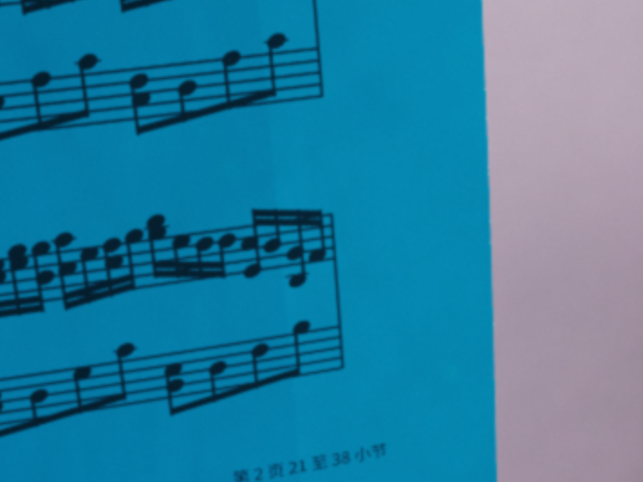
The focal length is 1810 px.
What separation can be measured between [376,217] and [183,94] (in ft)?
0.10

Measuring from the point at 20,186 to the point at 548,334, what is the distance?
613mm

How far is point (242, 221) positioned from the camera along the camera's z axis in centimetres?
24.5

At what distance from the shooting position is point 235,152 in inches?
9.53

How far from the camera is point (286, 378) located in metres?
0.26

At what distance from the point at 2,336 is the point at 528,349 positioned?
602mm

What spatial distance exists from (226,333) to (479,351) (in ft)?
0.12

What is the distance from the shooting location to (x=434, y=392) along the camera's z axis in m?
0.26

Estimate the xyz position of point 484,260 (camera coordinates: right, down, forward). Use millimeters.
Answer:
(23, 3, 256)

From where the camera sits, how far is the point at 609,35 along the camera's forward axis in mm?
793

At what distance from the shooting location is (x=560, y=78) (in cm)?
78.8

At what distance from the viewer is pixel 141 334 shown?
0.812ft

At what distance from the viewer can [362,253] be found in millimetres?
251

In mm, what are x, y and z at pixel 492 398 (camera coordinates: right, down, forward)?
(25, 23, 265)

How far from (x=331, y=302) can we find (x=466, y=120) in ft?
0.10

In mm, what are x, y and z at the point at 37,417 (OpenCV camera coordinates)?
(-38, 24, 248)

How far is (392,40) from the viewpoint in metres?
0.24
